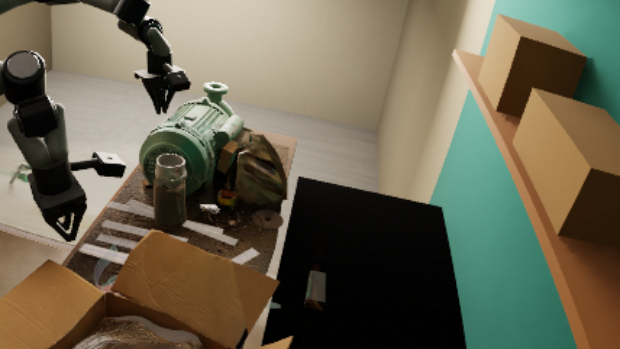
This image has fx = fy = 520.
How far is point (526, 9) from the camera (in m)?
1.36
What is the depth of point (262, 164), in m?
1.48
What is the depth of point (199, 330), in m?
0.93
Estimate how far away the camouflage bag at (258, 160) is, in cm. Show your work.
Actual span ≈ 19.9 cm
Edge pixels: (258, 133), (258, 204)
Span in the image = 204 − 133 = 71 px
Distance = focal length × actual span / span in the image = 520 × 19.9 / 71 = 145.7 cm
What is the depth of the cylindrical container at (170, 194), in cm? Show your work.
Actual span ≈ 18.9 cm
Edge pixels: (170, 153), (170, 227)
Span in the image = 227 − 153 = 74 px
Distance = focal length × actual span / span in the image = 520 × 18.9 / 74 = 132.8 cm
